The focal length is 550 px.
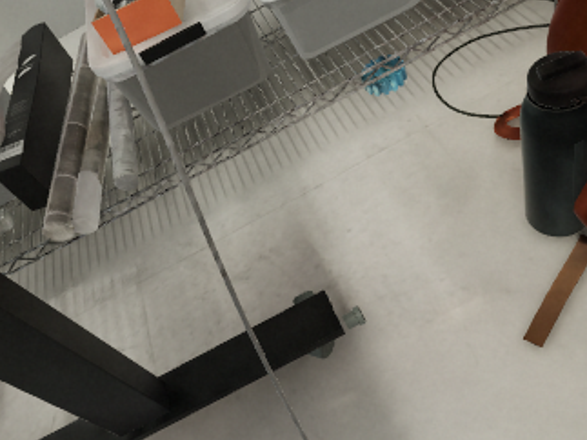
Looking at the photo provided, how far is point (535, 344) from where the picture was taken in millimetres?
713

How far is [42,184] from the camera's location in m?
1.01

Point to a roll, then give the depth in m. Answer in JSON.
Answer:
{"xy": [80, 110], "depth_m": 1.121}

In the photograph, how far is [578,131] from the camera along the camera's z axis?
0.62m

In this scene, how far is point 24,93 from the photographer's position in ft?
3.58

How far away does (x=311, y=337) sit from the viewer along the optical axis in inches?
29.38

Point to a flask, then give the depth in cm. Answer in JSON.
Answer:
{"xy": [558, 86], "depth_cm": 59.5}

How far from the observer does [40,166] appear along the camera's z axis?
102.1 cm

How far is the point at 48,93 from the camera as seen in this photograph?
3.728 feet

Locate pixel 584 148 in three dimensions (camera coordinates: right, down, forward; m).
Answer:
(0.344, -0.085, 0.645)

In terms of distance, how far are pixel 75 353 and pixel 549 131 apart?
592mm

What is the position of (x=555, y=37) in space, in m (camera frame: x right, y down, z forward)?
(0.336, -0.235, 0.699)

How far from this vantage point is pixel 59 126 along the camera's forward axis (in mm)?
1138
